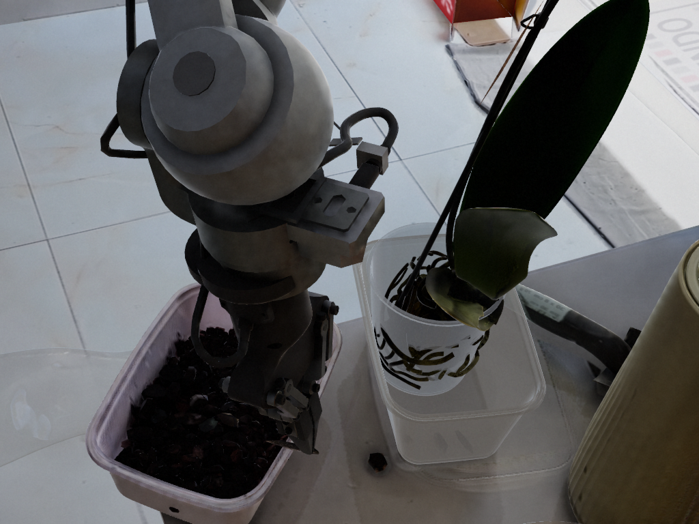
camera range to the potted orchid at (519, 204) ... 34 in
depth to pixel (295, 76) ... 21 in
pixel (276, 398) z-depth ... 26 in
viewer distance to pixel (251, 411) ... 34 in
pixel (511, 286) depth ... 31 in
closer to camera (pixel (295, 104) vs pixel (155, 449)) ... pixel (295, 104)
